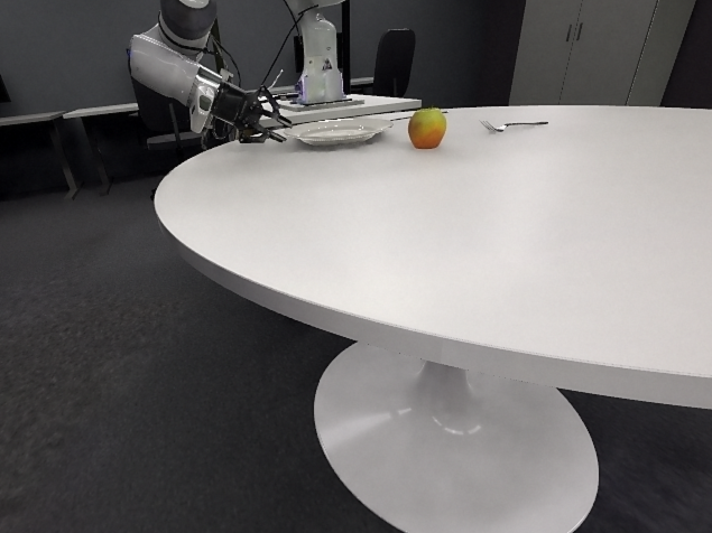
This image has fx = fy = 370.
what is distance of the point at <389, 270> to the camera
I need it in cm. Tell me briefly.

Around 32.3cm.

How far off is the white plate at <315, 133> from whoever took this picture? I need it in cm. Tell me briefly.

Around 90.6cm.

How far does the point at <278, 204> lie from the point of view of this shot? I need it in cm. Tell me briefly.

I'd say 47.7cm.

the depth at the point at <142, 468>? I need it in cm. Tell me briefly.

Roughly 88.0cm from the viewpoint.

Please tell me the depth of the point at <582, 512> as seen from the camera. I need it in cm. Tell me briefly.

89.7cm from the camera.

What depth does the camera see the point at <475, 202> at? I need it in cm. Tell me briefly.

Depth: 47.1cm.

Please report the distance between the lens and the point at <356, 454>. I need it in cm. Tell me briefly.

The camera is 95.8cm from the point at <356, 454>.

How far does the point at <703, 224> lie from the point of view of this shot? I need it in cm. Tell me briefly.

The camera is 40.6cm from the point at <703, 224>.

